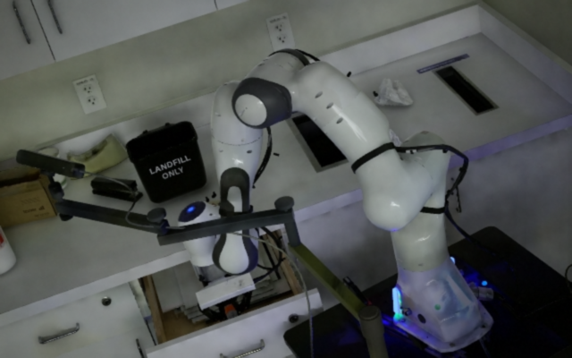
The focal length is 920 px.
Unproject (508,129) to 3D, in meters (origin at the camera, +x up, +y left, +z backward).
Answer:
(0.132, -0.595, -2.461)

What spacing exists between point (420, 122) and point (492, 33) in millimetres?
484

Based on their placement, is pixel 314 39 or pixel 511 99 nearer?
pixel 511 99

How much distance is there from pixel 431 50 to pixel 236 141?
1.218 meters

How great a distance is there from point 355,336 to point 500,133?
0.746 m

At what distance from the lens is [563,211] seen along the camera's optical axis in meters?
2.651

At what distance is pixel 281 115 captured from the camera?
1.780 meters

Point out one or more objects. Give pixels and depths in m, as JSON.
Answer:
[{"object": "crumpled paper", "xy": [391, 98], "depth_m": 2.655}, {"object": "black landfill bin", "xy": [158, 163], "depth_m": 2.451}]

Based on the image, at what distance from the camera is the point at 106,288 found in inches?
91.70

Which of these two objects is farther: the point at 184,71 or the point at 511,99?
the point at 184,71

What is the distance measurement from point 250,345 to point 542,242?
99.0 centimetres

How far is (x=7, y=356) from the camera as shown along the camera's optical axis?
2.381 m

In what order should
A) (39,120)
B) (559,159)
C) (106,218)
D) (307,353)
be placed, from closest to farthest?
(106,218)
(307,353)
(559,159)
(39,120)

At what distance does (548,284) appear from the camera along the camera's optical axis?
2.052m

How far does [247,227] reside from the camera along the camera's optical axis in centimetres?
172.4

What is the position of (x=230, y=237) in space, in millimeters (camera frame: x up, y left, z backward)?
(-125, 119, -1968)

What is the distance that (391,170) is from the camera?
1.749 meters

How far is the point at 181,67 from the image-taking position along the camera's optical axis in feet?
9.104
